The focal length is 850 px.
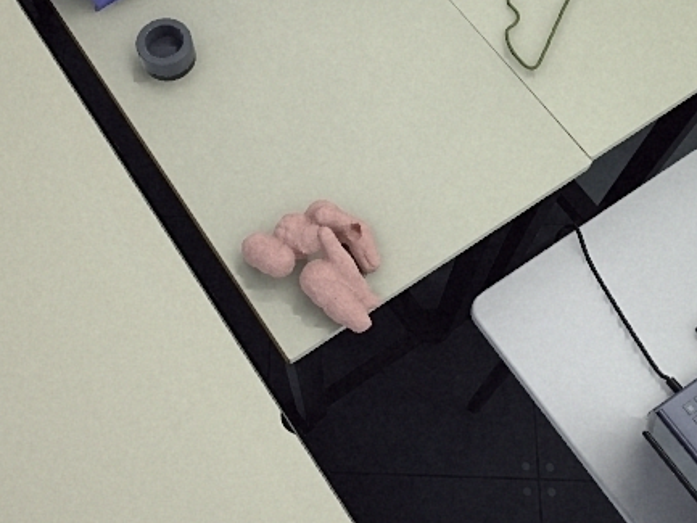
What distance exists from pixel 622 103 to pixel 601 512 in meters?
0.882

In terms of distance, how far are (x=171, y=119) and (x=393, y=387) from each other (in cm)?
84.4

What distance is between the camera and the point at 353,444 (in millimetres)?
1602

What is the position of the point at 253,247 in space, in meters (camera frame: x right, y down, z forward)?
(-0.096, -0.015, 0.859)

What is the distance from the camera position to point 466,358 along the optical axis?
5.446 ft

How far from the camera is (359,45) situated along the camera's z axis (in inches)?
38.93

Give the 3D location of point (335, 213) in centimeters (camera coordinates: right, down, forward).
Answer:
(-1.3, -4.8, 84.7)

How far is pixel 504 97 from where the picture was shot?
3.171 ft

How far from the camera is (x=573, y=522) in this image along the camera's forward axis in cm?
156.0

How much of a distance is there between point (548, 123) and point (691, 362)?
34.9cm

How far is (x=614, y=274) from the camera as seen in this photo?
1087mm

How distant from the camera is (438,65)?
981mm

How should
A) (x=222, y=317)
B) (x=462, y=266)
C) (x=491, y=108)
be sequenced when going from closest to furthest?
(x=491, y=108), (x=462, y=266), (x=222, y=317)

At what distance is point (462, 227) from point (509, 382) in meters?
0.801

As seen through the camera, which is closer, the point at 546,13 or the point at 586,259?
the point at 546,13

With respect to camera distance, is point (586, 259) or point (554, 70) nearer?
point (554, 70)

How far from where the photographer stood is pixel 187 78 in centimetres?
97.3
